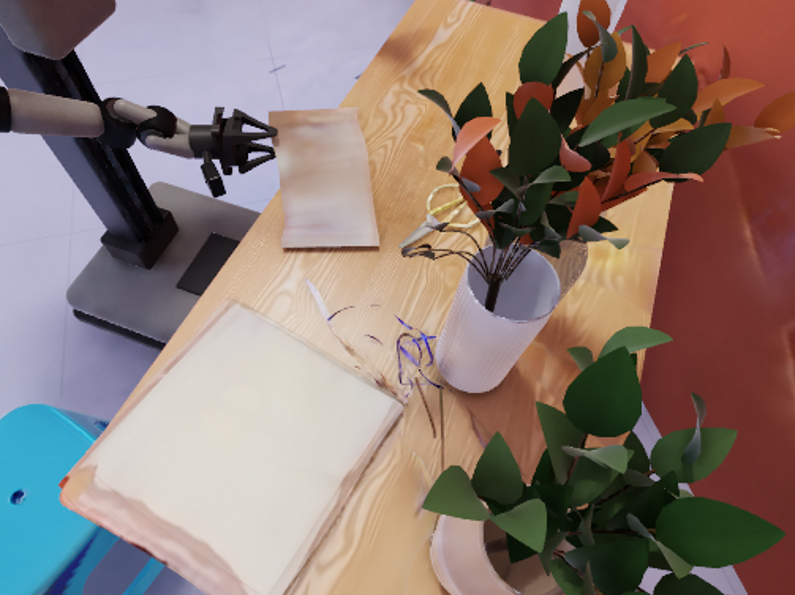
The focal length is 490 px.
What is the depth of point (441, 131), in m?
0.879
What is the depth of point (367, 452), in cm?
58.2
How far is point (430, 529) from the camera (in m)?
0.552
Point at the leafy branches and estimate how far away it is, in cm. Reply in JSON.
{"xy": [531, 169], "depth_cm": 29.7}
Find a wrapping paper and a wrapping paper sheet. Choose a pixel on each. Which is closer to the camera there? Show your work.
Wrapping paper: at (315, 177), depth ≈ 80.6 cm
Wrapping paper sheet: at (101, 490), depth ≈ 56.1 cm
Comparison: 56.1 < 80.6
Closer: wrapping paper sheet
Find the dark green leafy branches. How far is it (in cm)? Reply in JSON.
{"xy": [670, 526], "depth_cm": 23.2}
